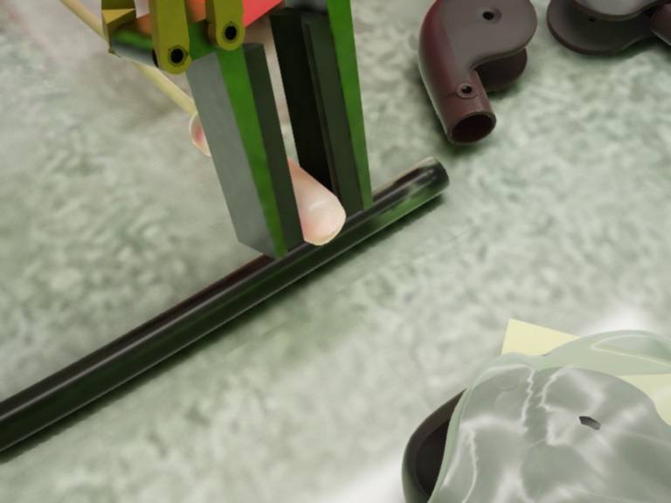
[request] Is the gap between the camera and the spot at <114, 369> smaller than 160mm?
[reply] No.
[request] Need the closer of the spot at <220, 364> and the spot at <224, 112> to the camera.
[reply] spot at <224, 112>
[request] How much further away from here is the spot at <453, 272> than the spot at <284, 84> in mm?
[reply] 65
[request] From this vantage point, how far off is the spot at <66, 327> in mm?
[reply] 419
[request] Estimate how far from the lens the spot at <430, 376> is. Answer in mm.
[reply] 417
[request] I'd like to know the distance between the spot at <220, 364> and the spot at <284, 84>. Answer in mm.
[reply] 104
